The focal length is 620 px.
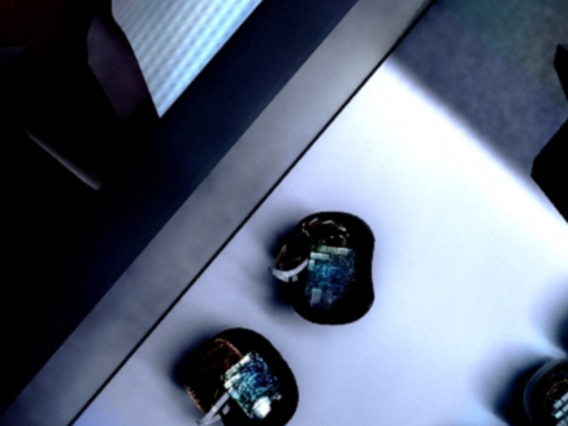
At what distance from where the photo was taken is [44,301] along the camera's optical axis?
0.191m

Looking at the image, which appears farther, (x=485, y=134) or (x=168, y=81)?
(x=485, y=134)

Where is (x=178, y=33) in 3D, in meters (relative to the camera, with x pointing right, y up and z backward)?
(-0.065, 0.111, -0.381)

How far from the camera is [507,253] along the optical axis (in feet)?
1.726

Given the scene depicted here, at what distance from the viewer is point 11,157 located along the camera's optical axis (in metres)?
0.089

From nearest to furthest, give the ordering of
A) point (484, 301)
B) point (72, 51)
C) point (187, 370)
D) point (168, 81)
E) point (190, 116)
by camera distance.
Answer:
point (190, 116) → point (168, 81) → point (187, 370) → point (484, 301) → point (72, 51)

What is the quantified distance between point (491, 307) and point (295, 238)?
0.602 ft

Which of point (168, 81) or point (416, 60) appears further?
point (416, 60)

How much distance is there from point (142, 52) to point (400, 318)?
302 millimetres

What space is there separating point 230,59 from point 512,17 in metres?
0.416

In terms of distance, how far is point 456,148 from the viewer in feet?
1.728

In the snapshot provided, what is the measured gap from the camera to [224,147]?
0.625ft

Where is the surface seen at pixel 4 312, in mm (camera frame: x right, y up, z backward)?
(-85, -30, -191)

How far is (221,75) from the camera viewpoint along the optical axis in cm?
19.0

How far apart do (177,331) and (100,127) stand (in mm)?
296

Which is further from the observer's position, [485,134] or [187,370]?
[485,134]

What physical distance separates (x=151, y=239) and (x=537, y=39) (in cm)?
45.1

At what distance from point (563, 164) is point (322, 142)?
1.446 ft

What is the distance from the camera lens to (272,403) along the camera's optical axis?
0.493 meters

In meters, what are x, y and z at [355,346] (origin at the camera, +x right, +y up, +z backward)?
(0.061, -0.113, -0.527)

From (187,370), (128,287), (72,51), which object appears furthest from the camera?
(72,51)

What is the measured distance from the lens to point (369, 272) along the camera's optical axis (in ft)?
1.634

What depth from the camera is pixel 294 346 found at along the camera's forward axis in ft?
1.732
